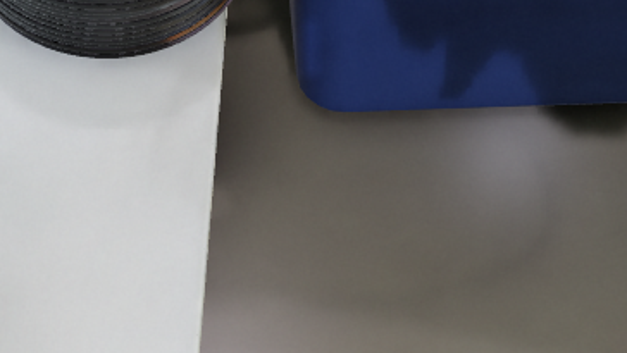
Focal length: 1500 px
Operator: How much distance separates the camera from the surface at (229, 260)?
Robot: Estimated at 935 millimeters.
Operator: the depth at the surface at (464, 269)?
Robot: Approximately 939 millimeters.
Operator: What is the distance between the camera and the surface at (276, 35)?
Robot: It's 1027 millimeters away.
